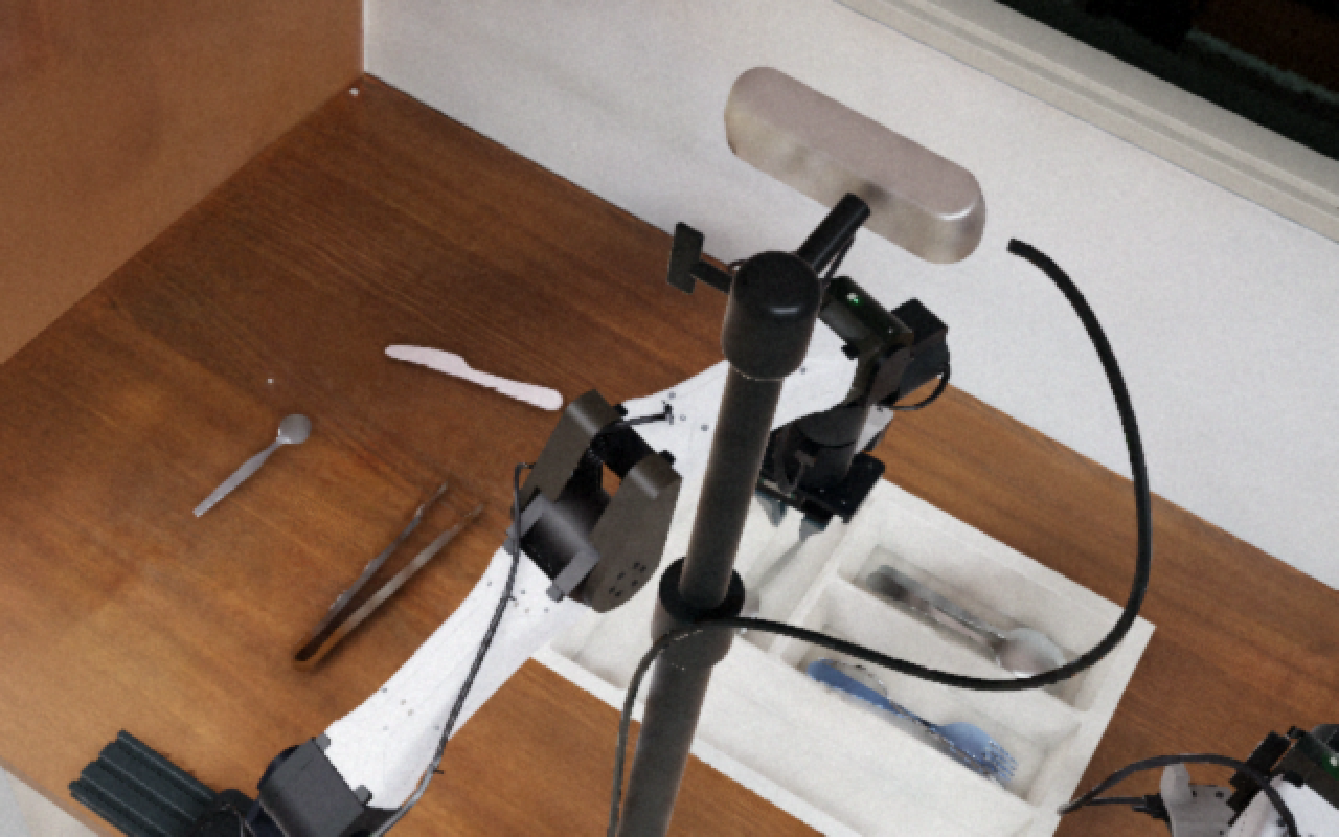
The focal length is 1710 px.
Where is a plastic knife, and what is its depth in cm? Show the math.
Location: (507, 386)
Edge pixels: (393, 345), (562, 402)
Span in the image = √((562 - 393)² + (402 - 345)²) = 178 px
Physical span ≈ 17.2 cm
Distance = focal length × physical span / span in the image = 1710 × 17.2 / 178 = 165.2 cm
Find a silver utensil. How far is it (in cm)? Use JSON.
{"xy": [291, 425], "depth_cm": 152.9}
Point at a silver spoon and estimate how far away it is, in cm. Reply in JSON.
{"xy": [1026, 660], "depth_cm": 146.0}
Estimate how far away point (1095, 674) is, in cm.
146.5
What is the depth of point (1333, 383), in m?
1.426
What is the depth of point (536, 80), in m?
1.713
